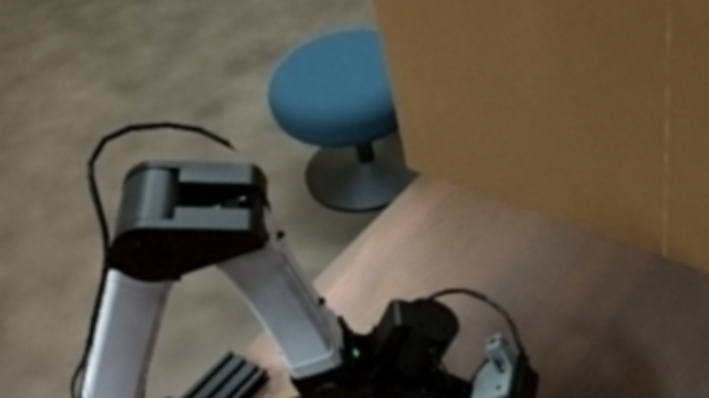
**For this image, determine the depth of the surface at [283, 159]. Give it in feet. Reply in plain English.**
Somewhere near 9.1 ft.

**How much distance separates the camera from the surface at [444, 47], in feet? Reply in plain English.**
I'd estimate 4.1 ft.

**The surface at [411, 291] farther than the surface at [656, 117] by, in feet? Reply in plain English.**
It's 0.6 ft farther away.

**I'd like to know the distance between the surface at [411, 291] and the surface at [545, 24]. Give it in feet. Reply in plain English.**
Around 1.2 ft, point to point.

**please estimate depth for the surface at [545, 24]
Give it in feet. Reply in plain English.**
The camera is 3.7 ft from the surface at [545, 24].

